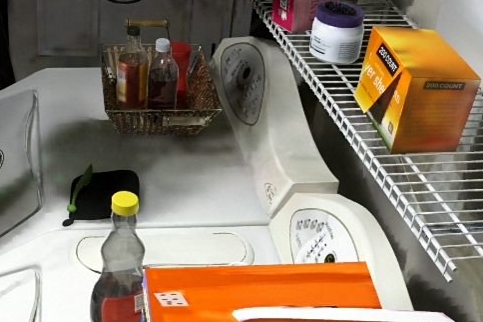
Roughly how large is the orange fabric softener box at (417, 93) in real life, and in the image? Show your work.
True size ~ 18.3 cm
Opposite edges: (359, 77), (471, 108)
Apparent size = sqrt((471 - 359)**2 + (108 - 77)**2) = 116 px
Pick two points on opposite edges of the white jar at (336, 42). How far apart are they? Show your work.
True size ~ 9.3 cm
Opposite edges: (310, 38), (361, 46)
Apparent size = sqrt((361 - 310)**2 + (46 - 38)**2) = 52 px
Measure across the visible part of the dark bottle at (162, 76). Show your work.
True size ~ 6.8 cm
Opposite edges: (147, 76), (178, 78)
Apparent size = sqrt((178 - 147)**2 + (78 - 76)**2) = 31 px
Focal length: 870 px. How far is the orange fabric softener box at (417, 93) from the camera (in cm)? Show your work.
Depth = focal length * true size / apparent size = 870 * 18.3 / 116 = 137.2 cm
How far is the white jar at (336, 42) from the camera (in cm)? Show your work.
Depth = focal length * true size / apparent size = 870 * 9.3 / 52 = 155.6 cm
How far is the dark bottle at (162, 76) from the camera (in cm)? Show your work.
Depth = focal length * true size / apparent size = 870 * 6.8 / 31 = 190.8 cm
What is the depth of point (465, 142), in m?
1.664
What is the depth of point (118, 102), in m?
2.004
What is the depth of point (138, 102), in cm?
199.0
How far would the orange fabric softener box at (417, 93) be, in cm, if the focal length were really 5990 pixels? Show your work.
Depth = focal length * true size / apparent size = 5990 * 18.3 / 116 = 945.0 cm
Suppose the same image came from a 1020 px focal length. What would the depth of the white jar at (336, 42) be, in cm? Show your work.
Depth = focal length * true size / apparent size = 1020 * 9.3 / 52 = 182.4 cm
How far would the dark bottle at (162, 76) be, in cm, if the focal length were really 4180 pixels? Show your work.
Depth = focal length * true size / apparent size = 4180 * 6.8 / 31 = 916.9 cm
